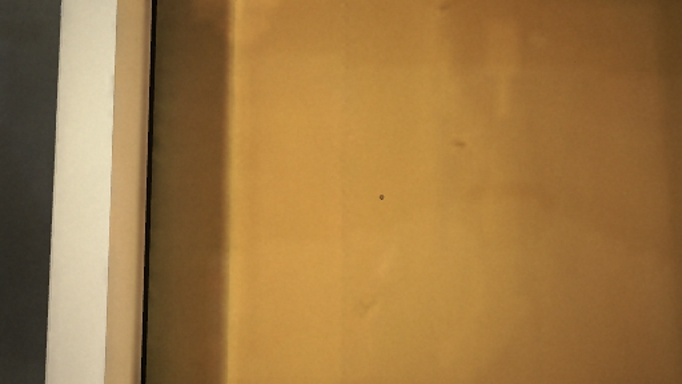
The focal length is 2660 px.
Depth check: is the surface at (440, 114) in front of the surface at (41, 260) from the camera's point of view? yep
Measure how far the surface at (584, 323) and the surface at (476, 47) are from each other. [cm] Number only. 7.5
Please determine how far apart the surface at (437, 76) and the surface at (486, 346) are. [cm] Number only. 6.9
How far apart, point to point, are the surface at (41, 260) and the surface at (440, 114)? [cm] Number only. 50.4
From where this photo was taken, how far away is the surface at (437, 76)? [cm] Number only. 63.6
